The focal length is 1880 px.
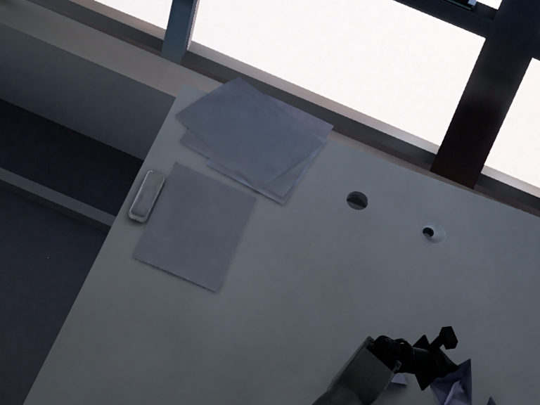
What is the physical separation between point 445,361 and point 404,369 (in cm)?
10.2

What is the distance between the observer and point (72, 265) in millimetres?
5058

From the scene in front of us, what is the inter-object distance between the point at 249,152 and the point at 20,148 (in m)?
1.010

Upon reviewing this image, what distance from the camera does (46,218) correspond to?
5126 millimetres

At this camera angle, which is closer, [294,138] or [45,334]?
[294,138]

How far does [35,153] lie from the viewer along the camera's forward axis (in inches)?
206.19

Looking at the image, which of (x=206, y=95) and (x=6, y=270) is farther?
(x=6, y=270)

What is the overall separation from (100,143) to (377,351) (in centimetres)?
159.4

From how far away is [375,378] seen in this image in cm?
387.6

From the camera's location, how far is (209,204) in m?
4.365

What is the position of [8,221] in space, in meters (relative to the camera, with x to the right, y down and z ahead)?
(-0.709, 0.052, 5.100)

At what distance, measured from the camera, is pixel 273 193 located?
441.2 centimetres

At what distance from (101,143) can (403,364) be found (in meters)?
1.591

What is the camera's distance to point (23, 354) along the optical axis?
4.885 m

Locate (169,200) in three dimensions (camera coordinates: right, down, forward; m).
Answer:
(-0.234, -0.004, 4.352)

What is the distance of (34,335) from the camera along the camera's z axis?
4.921 m

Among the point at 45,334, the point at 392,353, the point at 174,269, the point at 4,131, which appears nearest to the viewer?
the point at 392,353
